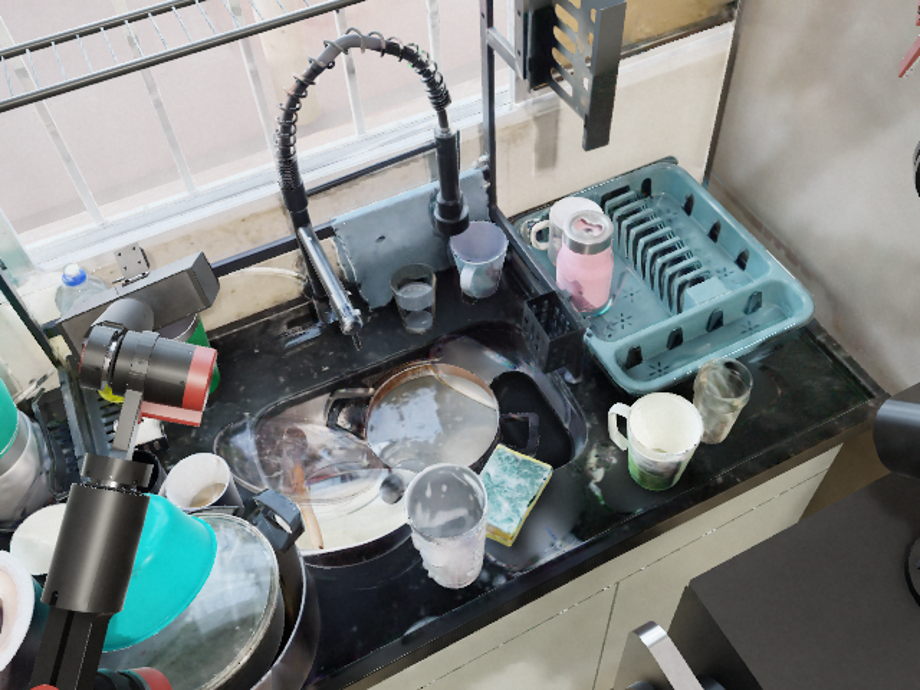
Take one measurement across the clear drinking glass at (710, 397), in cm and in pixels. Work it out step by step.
True size: about 6.0 cm
Edge pixels: (694, 392), (741, 408)
Apparent size = sqrt((741 - 694)^2 + (408 - 392)^2) = 50 px
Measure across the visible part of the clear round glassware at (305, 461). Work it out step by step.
True size: about 22.6 cm
Edge pixels: (215, 438), (377, 481)
Apparent size = sqrt((377 - 215)^2 + (481 - 438)^2) = 168 px
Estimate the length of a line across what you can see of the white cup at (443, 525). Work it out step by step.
True size: about 8.3 cm
Edge pixels: (410, 525), (485, 525)
Apparent size = 485 - 410 = 75 px
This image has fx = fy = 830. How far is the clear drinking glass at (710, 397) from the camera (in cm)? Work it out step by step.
Distance = focal length * true size / apparent size = 830 * 6.0 / 50 = 99.6 cm
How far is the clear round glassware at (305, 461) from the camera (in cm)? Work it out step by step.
Distance = focal length * true size / apparent size = 830 * 22.6 / 168 = 111.7 cm
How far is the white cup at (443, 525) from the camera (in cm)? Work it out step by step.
Distance = focal length * true size / apparent size = 830 * 8.3 / 75 = 91.9 cm
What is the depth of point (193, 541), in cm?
88.0
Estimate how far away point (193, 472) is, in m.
1.05
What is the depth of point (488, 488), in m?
1.09
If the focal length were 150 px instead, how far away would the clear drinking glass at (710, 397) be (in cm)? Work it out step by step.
Distance = focal length * true size / apparent size = 150 * 6.0 / 50 = 18.0 cm
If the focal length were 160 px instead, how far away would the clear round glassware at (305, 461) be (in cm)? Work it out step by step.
Distance = focal length * true size / apparent size = 160 * 22.6 / 168 = 21.5 cm
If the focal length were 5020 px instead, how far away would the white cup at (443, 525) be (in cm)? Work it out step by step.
Distance = focal length * true size / apparent size = 5020 * 8.3 / 75 = 555.5 cm
